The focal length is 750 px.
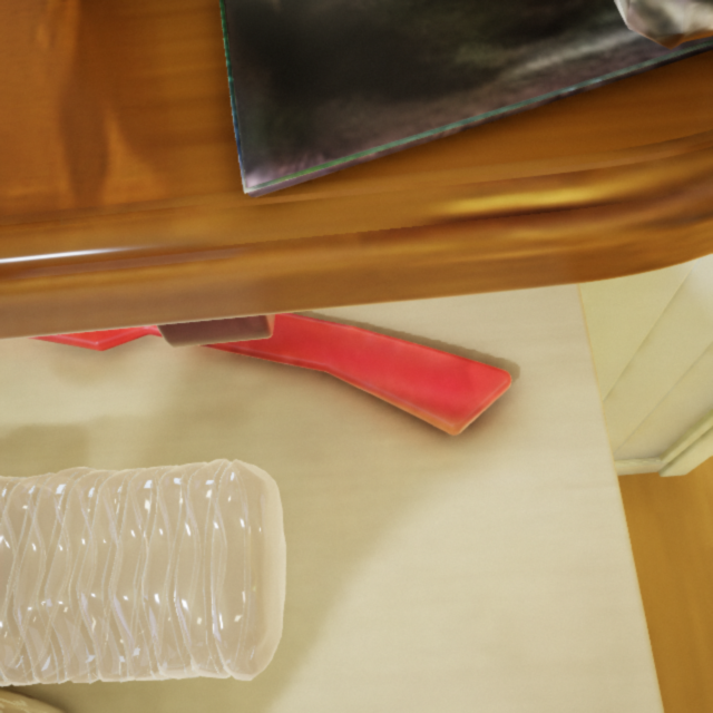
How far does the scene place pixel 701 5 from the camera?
0.142 meters

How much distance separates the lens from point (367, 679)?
275 mm

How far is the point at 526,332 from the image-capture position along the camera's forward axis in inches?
12.70

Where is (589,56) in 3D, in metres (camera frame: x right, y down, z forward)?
(0.056, -0.072, 0.179)

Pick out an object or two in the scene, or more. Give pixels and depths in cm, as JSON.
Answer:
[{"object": "clear bottle", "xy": [120, 616], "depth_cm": 23.6}, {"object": "red spatula", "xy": [419, 393], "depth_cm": 30.5}]

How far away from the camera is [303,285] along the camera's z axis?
0.631ft

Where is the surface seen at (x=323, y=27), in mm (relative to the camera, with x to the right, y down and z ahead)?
(-8, -83, 189)

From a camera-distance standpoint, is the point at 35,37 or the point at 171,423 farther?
the point at 171,423

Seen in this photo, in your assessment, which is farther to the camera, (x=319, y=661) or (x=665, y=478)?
(x=665, y=478)

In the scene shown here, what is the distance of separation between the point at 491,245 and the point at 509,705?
176 millimetres

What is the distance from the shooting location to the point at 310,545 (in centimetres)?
29.5

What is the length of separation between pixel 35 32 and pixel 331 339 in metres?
0.162

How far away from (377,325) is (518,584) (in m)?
0.122

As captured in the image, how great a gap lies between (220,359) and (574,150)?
0.648 ft

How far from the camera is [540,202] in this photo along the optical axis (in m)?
0.174

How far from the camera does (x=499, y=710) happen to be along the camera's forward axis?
0.877ft

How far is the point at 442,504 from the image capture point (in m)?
0.297

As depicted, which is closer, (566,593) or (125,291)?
(125,291)
